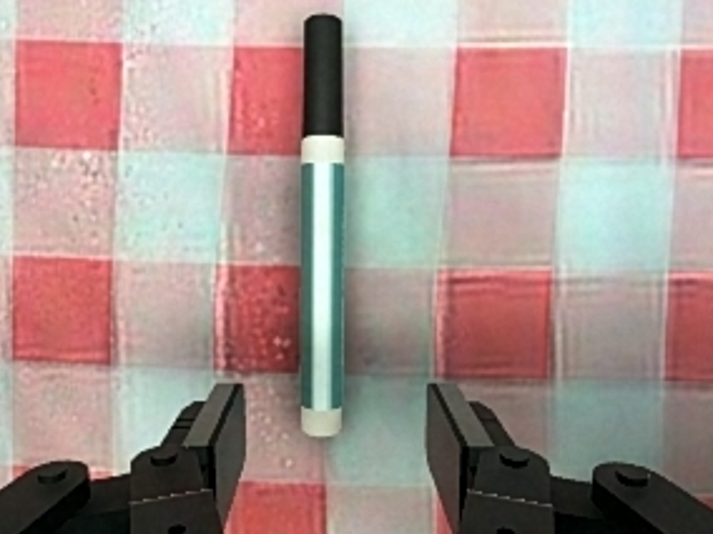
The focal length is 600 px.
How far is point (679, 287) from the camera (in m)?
0.218
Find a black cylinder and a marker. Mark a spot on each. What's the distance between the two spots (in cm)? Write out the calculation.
Black cylinder: at (322, 78), depth ≈ 20.7 cm
Marker: at (317, 191), depth ≈ 20.7 cm
Gap in the image plane ≈ 3.9 cm
Depth gap = 20.7 - 20.7 = 0.0 cm
Total distance = sqrt(gap in the image plane^2 + depth gap^2) = sqrt(3.9^2 + 0.0^2) = 3.9 cm
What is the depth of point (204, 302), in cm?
22.4
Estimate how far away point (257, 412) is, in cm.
22.4
